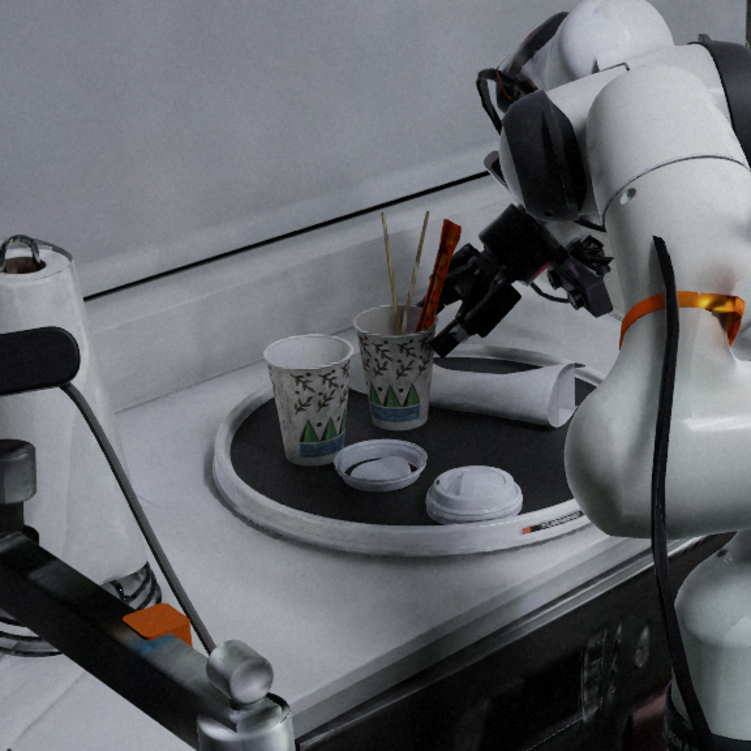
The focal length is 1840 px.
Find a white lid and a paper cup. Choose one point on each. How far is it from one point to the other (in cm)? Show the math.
White lid: pixel (486, 489), depth ≈ 173.7 cm
Paper cup: pixel (318, 364), depth ≈ 187.8 cm
Offset in the image plane ≈ 20.9 cm
Depth offset = 187.8 − 173.7 = 14.1 cm
Total distance = √(offset in the image plane² + depth offset²) = √(20.9² + 14.1²) = 25.2 cm
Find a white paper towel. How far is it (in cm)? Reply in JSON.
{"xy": [545, 398], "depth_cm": 189.3}
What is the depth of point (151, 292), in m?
2.082
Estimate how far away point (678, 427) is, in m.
1.146
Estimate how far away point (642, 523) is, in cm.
115.9
